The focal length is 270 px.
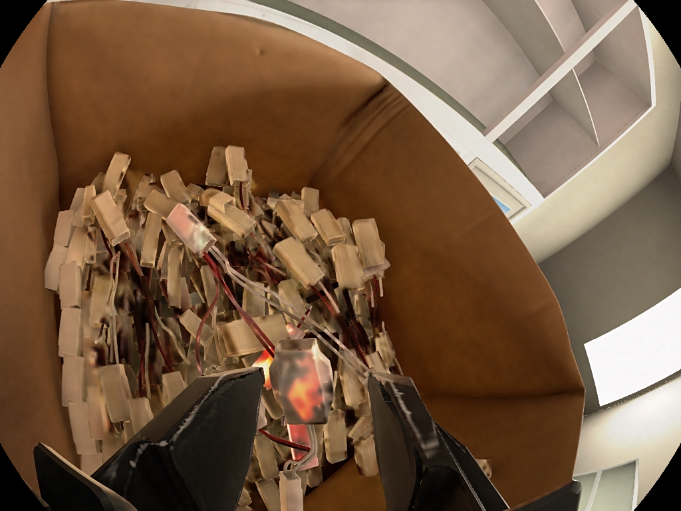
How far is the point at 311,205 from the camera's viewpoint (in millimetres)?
220

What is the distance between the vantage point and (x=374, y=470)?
12.7 centimetres

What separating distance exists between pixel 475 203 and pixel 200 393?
0.181 metres

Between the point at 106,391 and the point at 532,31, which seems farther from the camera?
the point at 532,31

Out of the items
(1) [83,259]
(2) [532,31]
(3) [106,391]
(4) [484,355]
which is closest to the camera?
(3) [106,391]

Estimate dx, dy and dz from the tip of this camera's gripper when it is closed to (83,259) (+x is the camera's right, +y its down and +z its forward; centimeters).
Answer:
(-12.5, -3.7, 1.5)

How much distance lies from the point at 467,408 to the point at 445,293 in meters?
0.095

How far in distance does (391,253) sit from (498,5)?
1.100 meters

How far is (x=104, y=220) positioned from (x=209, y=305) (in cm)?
7.5

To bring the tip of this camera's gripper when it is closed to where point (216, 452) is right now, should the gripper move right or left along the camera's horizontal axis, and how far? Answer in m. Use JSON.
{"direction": "left", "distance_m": 0.016}

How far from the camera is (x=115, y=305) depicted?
0.099 metres

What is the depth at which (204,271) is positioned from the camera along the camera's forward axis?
0.470ft

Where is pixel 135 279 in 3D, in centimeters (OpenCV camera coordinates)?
(-10.7, 1.3, 11.1)

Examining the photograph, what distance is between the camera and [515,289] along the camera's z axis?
147 mm

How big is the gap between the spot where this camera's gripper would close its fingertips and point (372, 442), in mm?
102

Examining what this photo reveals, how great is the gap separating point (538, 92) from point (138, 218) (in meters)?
1.010

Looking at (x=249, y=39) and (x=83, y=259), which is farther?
(x=249, y=39)

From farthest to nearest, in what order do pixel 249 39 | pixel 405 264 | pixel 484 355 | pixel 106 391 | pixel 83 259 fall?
1. pixel 405 264
2. pixel 484 355
3. pixel 249 39
4. pixel 83 259
5. pixel 106 391

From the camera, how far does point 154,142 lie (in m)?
0.146

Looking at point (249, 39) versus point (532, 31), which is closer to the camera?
point (249, 39)

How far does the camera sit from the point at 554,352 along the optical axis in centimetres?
12.5

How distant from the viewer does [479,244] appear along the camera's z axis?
164 millimetres

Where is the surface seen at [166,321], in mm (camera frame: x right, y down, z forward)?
(-88, 33, 113)

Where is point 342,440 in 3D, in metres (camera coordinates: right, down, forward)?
(0.001, 0.108, 0.131)

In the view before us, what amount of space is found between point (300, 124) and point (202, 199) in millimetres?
108

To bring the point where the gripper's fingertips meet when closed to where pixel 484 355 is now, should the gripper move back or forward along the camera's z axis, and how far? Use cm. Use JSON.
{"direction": "forward", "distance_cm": 9.0}

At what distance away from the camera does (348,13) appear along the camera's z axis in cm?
68.8
